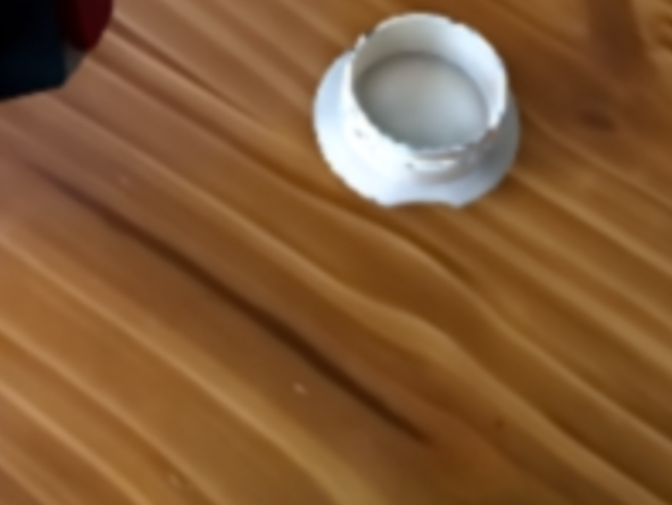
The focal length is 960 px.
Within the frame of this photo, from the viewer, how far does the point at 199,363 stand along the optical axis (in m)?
0.278

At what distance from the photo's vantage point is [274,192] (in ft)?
0.982

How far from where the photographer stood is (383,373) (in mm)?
280

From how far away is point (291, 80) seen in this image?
0.315m

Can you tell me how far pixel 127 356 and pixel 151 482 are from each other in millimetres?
35

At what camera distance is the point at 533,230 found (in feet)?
0.985

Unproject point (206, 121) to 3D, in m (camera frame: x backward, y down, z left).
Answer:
(-0.307, -0.042, 0.040)

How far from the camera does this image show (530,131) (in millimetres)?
314

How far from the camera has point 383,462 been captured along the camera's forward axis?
0.887 ft

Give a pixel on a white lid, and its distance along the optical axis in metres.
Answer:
(414,93), 0.310 metres

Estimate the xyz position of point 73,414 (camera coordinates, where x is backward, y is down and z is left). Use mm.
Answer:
(-271, 42, 69)

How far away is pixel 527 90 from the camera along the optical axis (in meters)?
0.320
